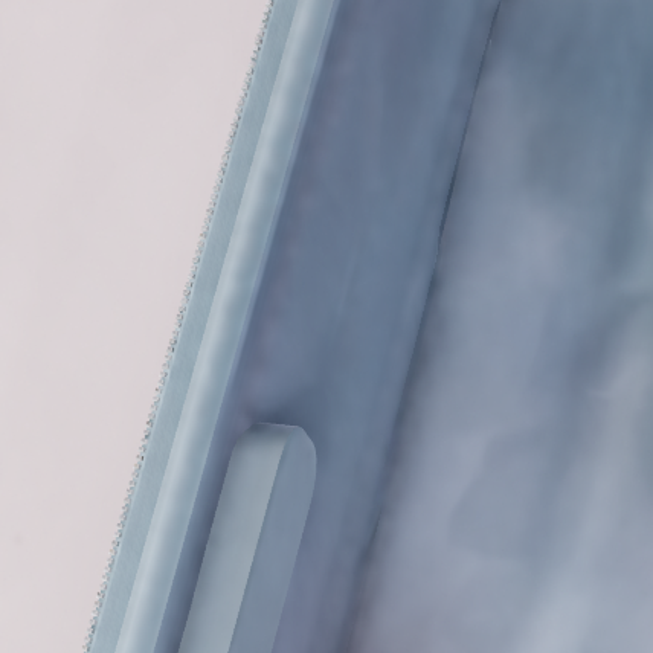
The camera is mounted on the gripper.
Q1. Looking at this photo, what's the depth of point (342, 305)?
A1. 431 mm.

Q2. the depth at point (337, 418)?
A2. Looks like 436 mm.

Q3. So how far is point (403, 269) from point (261, 441)?
A3. Roughly 97 mm in a straight line.

Q4. Which is more close to camera, point (261, 441) or point (594, 80)?
A4. Pretty sure it's point (261, 441).

Q5. Say how far point (603, 365) is from point (594, 80).
A5. Best guess: 81 mm.

